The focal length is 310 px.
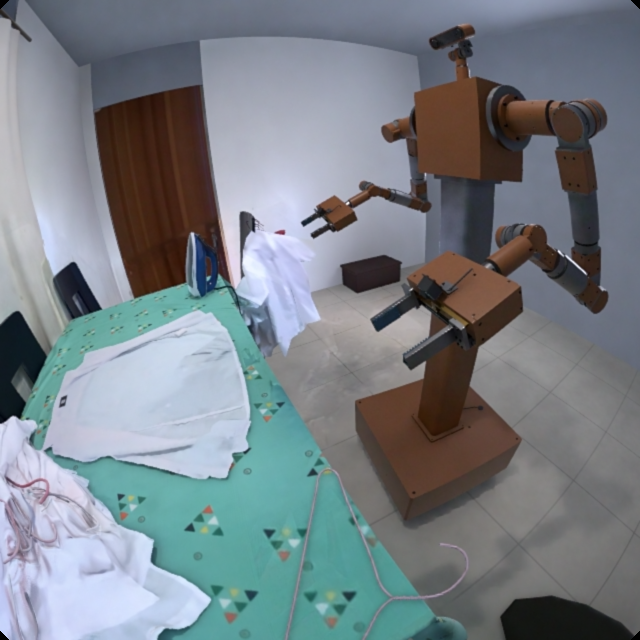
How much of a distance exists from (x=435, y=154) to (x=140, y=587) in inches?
43.56

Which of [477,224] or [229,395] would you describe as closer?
[229,395]

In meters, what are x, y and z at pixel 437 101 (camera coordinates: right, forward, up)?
(0.313, 0.633, 0.582)

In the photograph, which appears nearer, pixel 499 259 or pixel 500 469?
pixel 499 259

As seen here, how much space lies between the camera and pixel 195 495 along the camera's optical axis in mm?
425

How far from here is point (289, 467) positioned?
1.557ft

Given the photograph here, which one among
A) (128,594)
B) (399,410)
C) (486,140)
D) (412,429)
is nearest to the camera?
(128,594)

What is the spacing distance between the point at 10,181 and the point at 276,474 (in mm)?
1411

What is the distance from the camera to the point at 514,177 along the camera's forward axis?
0.625 metres

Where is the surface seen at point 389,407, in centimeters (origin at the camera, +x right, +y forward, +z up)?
(31.3, 132.1, -39.4)

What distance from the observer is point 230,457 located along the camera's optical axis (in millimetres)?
492

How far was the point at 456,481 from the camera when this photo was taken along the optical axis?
96.7 centimetres

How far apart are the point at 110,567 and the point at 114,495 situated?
0.175m

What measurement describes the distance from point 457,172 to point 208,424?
2.721 feet

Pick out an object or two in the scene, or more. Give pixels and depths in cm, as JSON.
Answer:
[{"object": "white shirt", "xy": [158, 414], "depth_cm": 59.3}, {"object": "black chair", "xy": [68, 279], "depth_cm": 123.8}, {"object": "blue steam iron", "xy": [199, 278], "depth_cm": 109.6}, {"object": "white shirts", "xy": [270, 289], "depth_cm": 141.6}]

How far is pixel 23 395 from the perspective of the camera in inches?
26.97

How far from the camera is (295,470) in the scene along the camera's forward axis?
46.8cm

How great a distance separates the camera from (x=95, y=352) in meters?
0.837
